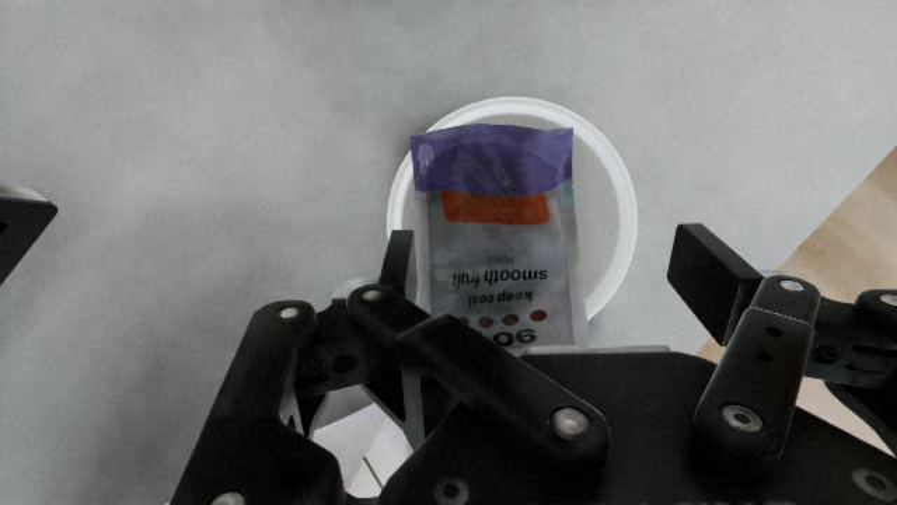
How far must I push the gripper forward so the fingertips line up with the spot at [792, 131]? Give it in mm. Write numbers in words. sixty-nine millimetres
Looking at the wrist feed, should the fingers be moved up or down to point at the spot at [792, 131]? up
Checking alignment with the spot at [353, 230]: does the arm go left or right? left
How far sideways must you move the gripper to be aligned with the spot at [792, 131]? Give it in mm. Write numbers in words. right: one hundred twenty-six millimetres
Relative to my fingertips, how far to the side is the spot at [732, 69]? Give it in mm. Write numbers in words. right: ninety-nine millimetres
